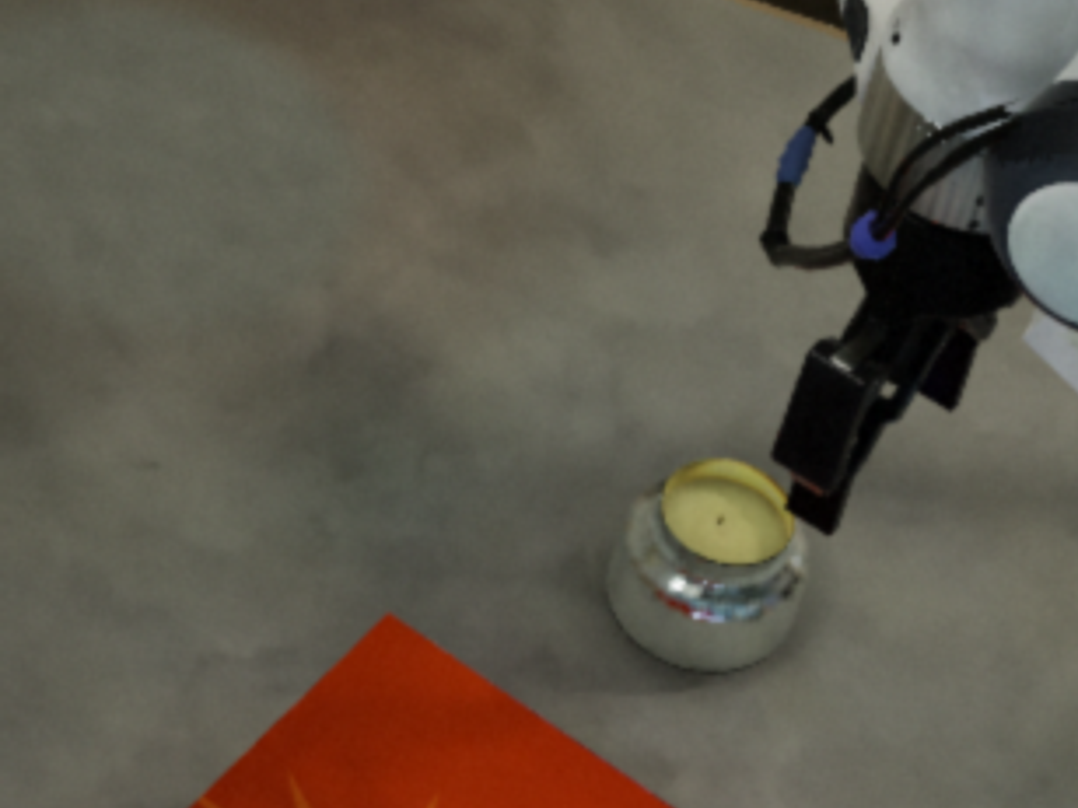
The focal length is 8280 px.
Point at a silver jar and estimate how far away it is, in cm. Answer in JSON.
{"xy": [691, 540], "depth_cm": 347.1}
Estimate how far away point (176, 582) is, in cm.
345.0
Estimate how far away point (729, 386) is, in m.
3.59
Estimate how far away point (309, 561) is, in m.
3.47
